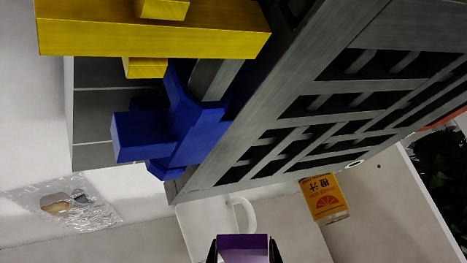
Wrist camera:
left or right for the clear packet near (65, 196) The answer is left.
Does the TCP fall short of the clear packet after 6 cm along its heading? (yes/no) Yes.
